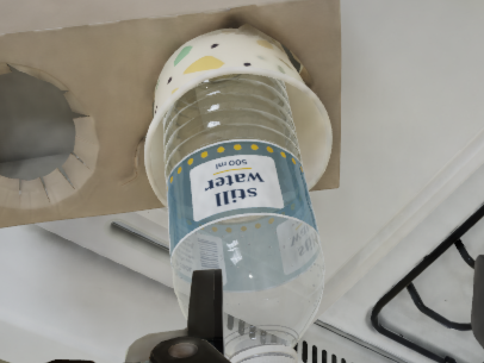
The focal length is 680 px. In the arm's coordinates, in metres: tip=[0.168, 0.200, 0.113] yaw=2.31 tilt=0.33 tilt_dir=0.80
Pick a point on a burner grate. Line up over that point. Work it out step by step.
Burner grate: at (448, 241)
Where the gripper would land: (263, 24)
Gap right in the image ≈ 0.165 m
Gap up in the image ≈ -0.240 m
Image right, in the arm's axes = (cos(yaw), sin(yaw)) = (cos(2.31), sin(2.31)) = (-0.674, 0.739)
Image up, in the arm's axes = (-sin(yaw), cos(yaw)) = (-0.739, -0.674)
Move = gap right · image right + gap up · image up = 0.165 · (-0.674, 0.739) + (-0.240) · (-0.739, -0.674) = (0.066, 0.284) m
Target = tip + move = (0.168, 0.200) + (0.066, 0.284) = (0.234, 0.484) m
Length of the move = √(0.066² + 0.284²) = 0.292 m
Lined up to begin with (within 0.02 m)? 0.292 ≥ 0.02, so no
